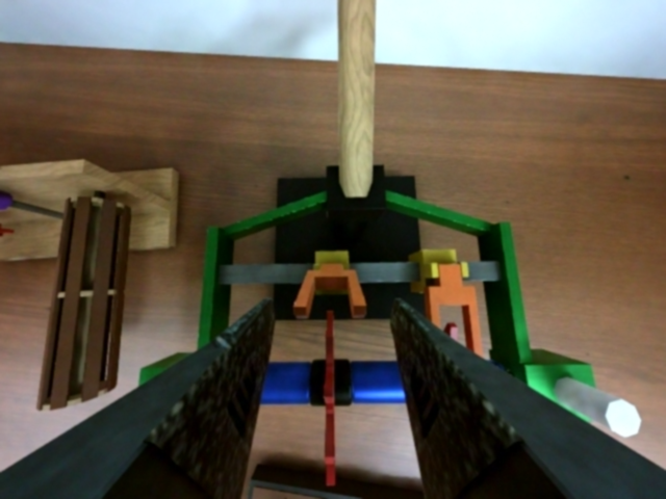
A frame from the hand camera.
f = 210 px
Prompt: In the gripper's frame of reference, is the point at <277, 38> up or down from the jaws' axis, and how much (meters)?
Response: up 0.182 meters

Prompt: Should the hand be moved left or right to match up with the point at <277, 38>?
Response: left

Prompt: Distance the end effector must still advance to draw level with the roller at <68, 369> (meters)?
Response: 0.025 meters

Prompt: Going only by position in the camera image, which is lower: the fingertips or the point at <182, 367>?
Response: the point at <182, 367>

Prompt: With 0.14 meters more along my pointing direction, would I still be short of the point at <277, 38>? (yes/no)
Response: yes

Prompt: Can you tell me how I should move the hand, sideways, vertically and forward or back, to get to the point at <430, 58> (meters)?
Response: right 0.142 meters, up 0.161 meters, forward 0.330 meters

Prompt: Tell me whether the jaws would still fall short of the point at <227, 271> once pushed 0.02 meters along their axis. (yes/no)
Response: yes

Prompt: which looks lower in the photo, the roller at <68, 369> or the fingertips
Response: the roller at <68, 369>

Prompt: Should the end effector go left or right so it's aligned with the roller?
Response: left

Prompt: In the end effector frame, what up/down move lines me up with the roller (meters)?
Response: down 0.092 meters

